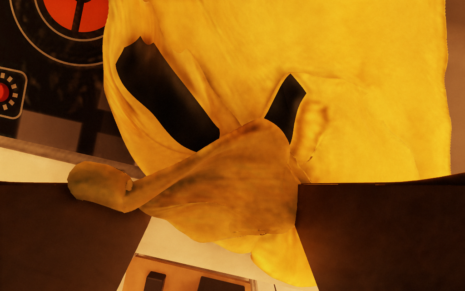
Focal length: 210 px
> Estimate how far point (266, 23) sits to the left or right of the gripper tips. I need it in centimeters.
2.4 centimeters right
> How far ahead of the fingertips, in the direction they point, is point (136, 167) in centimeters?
2.7 centimeters
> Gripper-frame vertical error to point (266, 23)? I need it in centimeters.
6.8 centimeters up
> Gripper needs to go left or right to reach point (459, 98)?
right
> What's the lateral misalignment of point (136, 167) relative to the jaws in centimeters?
5.3 centimeters left
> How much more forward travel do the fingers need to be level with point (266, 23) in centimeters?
6.1 centimeters
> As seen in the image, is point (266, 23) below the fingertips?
no
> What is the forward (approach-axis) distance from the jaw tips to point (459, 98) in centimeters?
10.8 centimeters
